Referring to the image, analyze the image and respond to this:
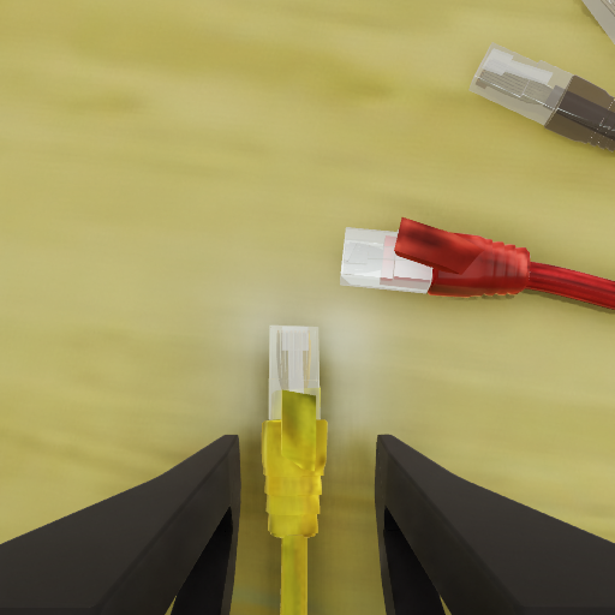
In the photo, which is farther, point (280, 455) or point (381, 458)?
point (280, 455)

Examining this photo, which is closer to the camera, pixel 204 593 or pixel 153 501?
pixel 153 501

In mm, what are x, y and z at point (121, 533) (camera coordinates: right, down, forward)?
(-19, 23, 68)

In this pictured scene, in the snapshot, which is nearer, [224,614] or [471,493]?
[471,493]

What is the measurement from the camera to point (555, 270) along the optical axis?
0.523ft

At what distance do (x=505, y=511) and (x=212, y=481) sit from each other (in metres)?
0.041

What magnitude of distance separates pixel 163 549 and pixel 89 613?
0.063 feet

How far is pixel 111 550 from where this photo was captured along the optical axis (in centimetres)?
6.4

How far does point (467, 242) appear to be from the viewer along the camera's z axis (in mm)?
155

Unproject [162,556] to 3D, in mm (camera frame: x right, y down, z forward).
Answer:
(-15, 26, 70)

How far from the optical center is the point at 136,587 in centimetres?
6.1

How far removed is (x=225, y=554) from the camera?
0.111 metres

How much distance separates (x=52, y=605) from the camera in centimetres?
5.2

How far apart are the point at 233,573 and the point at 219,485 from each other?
2.5cm

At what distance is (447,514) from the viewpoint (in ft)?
0.246

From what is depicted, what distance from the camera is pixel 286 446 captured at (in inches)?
5.69

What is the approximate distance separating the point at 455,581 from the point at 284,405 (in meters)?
0.078

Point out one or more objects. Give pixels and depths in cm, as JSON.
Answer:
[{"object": "yellow network cable", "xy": [299, 544], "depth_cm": 14.3}]
